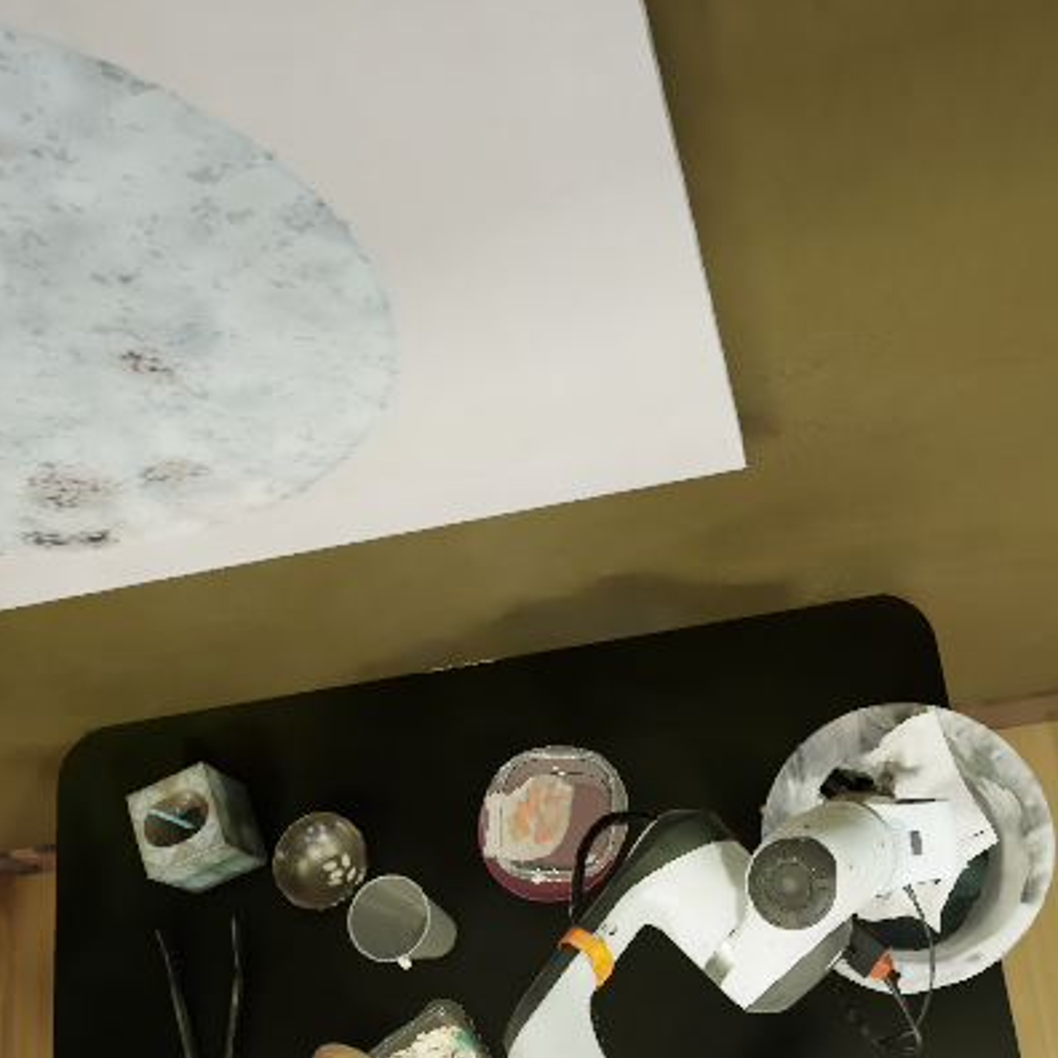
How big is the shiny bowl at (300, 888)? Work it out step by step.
Real size: about 12.3 cm
Opposite edges: (285, 895), (355, 825)
Apparent size = sqrt((355 - 285)^2 + (895 - 825)^2) = 99 px
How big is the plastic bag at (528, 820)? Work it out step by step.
Real size: about 10.3 cm
Opposite edges: (526, 859), (531, 777)
Apparent size = sqrt((531 - 526)^2 + (859 - 777)^2) = 82 px
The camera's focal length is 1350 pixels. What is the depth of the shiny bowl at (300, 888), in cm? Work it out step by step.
Depth = focal length * real size / apparent size = 1350 * 12.3 / 99 = 167.7 cm
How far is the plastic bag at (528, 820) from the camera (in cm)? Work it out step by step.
Depth = focal length * real size / apparent size = 1350 * 10.3 / 82 = 169.6 cm
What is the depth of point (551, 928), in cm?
167.5
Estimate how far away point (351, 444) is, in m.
1.116
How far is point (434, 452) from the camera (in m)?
1.143
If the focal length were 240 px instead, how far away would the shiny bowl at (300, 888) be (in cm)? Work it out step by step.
Depth = focal length * real size / apparent size = 240 * 12.3 / 99 = 29.8 cm
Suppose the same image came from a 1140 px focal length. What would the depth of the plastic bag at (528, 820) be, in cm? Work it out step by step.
Depth = focal length * real size / apparent size = 1140 * 10.3 / 82 = 143.2 cm
